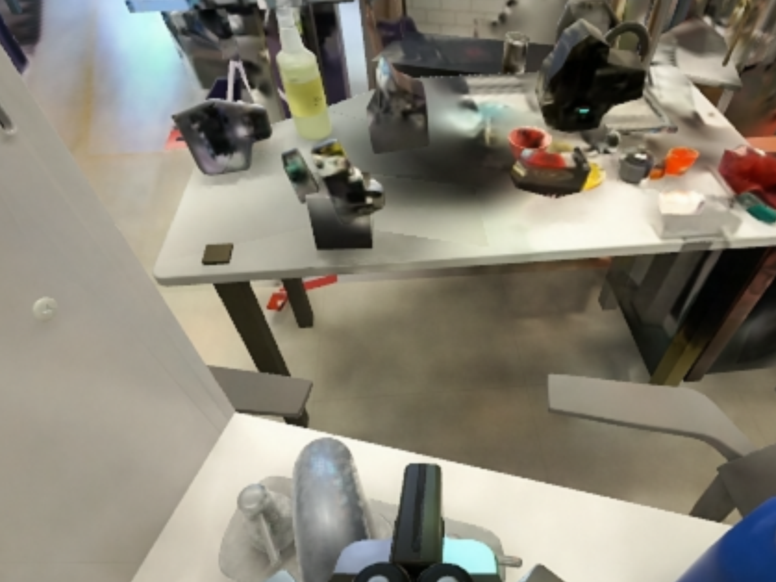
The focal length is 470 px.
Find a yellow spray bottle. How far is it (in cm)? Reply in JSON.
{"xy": [312, 117], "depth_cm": 101.6}
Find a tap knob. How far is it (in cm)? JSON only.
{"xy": [265, 521], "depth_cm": 22.6}
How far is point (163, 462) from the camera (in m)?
0.271
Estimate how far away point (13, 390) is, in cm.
18.1
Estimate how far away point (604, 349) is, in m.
1.454
